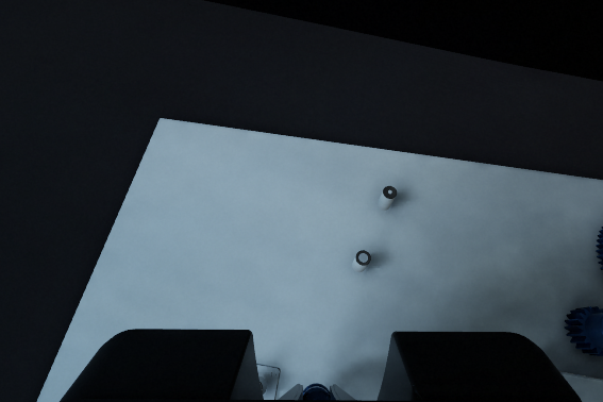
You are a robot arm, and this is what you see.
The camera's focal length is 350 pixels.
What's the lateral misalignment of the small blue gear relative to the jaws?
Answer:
right 131 mm
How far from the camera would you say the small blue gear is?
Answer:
about 166 mm
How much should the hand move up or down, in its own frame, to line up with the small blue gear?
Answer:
up 7 mm
